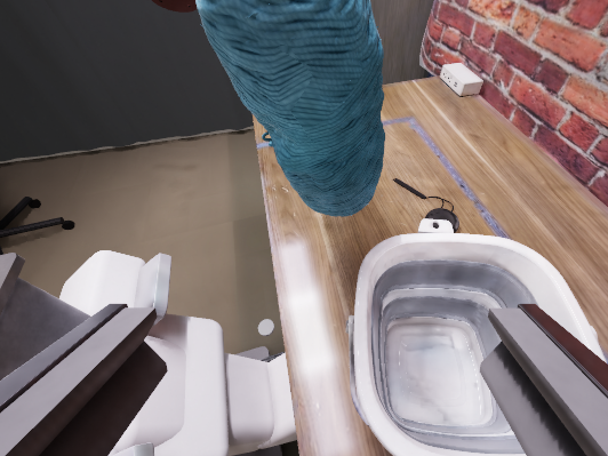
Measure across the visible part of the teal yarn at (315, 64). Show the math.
Real size ≈ 10.1 cm
Edge pixels: (233, 84), (382, 49)
Apparent size = √((382 - 233)² + (84 - 49)²) = 153 px
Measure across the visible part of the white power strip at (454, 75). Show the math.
Real size ≈ 15.6 cm
Edge pixels: (442, 65), (477, 93)
Apparent size = √((477 - 442)² + (93 - 65)²) = 45 px
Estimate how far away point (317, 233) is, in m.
0.63
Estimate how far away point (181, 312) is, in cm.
141.6
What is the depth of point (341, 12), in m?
0.16
